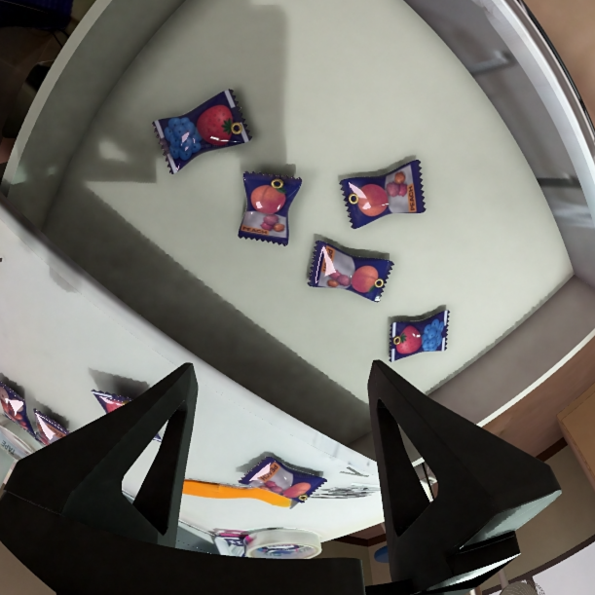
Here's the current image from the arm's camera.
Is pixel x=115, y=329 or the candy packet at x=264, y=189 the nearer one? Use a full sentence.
Between the candy packet at x=264, y=189 and pixel x=115, y=329, the nearer to the camera turns out to be pixel x=115, y=329.

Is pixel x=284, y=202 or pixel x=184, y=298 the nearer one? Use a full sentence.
Between pixel x=184, y=298 and pixel x=284, y=202, the nearer to the camera turns out to be pixel x=284, y=202.

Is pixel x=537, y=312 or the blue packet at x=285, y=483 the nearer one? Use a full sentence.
Between the blue packet at x=285, y=483 and pixel x=537, y=312, the nearer to the camera turns out to be the blue packet at x=285, y=483.

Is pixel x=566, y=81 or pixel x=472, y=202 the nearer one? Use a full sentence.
Between pixel x=472, y=202 and pixel x=566, y=81, the nearer to the camera turns out to be pixel x=566, y=81.

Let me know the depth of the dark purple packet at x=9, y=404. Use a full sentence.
The camera depth at the dark purple packet at x=9, y=404 is 17.1 centimeters.

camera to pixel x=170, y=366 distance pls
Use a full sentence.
Looking through the camera, pixel x=170, y=366 is about 15.9 centimeters away.

